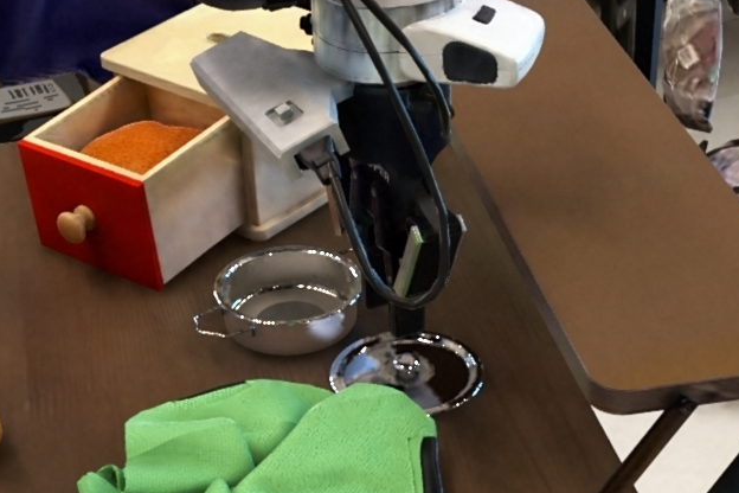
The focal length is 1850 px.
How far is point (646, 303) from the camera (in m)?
1.021
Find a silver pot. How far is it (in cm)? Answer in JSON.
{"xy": [291, 306], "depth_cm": 126.1}
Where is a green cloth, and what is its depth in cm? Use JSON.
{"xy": [313, 437], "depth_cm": 106.6}
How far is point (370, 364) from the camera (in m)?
1.197
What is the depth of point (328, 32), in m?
1.032
